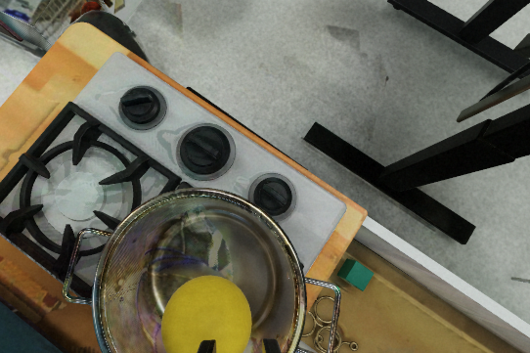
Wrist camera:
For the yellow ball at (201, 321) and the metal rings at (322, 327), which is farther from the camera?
the metal rings
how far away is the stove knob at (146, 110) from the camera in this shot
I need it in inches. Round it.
9 in
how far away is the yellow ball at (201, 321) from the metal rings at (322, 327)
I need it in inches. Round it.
9 in
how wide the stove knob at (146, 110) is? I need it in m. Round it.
0.04 m
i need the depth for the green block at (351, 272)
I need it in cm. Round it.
31 cm
